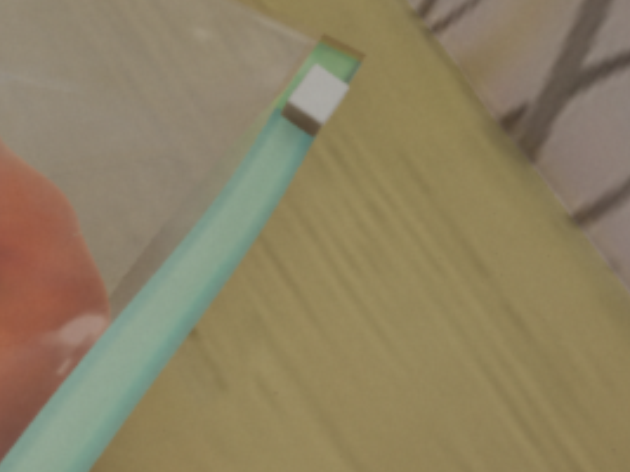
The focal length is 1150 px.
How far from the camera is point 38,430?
160 mm

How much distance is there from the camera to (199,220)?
8.50 inches

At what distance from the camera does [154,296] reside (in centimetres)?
19.0

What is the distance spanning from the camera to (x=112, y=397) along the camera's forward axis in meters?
0.17

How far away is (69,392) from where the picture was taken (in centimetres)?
16.6

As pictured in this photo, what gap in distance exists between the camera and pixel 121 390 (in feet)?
0.56

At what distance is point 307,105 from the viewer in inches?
9.83

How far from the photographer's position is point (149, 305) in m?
0.19
